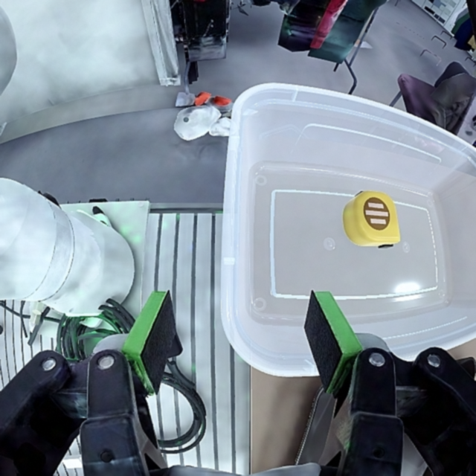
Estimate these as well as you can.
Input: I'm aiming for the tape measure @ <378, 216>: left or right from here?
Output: Right, I think.
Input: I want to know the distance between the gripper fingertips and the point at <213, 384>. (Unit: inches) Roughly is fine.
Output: My estimate: 12 inches.
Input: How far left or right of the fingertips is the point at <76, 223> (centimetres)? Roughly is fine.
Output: Roughly 18 centimetres left.
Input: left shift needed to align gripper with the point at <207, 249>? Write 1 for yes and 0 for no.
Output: 1
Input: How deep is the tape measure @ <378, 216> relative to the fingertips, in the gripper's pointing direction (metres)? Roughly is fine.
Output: Looks like 0.12 metres.
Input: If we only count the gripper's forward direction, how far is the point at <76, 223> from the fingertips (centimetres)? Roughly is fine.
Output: About 13 centimetres along the axis.
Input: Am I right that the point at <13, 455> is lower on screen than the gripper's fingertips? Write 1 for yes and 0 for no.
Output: 1.
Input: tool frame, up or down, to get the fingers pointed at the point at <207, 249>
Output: Shift down.
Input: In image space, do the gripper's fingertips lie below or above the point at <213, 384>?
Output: The gripper's fingertips appear above the point at <213, 384> in the photo.
